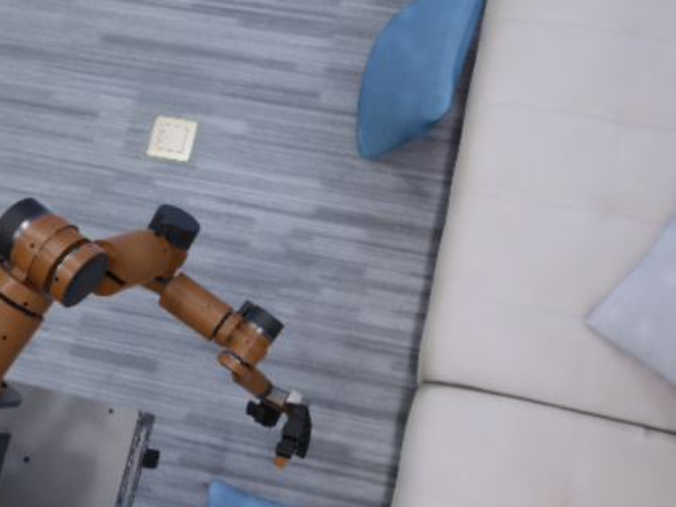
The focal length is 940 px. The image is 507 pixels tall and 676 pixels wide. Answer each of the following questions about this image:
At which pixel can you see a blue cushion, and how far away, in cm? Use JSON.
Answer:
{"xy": [411, 68], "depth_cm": 223.4}

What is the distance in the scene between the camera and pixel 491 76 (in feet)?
6.84

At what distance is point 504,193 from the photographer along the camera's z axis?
6.568ft

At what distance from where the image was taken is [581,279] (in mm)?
1946

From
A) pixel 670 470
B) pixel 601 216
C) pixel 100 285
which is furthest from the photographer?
pixel 601 216

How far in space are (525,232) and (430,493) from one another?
56.5cm

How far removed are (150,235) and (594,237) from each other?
90.3 cm

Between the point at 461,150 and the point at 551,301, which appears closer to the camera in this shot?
the point at 551,301

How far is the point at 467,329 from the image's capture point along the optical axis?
1943 mm

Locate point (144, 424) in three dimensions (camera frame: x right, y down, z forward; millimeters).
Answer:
(-415, 365, 1999)

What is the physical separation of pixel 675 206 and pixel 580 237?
0.677 ft

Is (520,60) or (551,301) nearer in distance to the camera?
(551,301)

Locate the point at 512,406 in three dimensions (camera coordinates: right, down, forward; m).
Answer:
(0.347, 0.305, 1.899)

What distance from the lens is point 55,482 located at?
1.92 metres

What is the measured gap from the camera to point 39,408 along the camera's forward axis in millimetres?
1961

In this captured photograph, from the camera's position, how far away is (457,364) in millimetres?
1934

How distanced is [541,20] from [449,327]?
710 millimetres

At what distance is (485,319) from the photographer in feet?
6.37
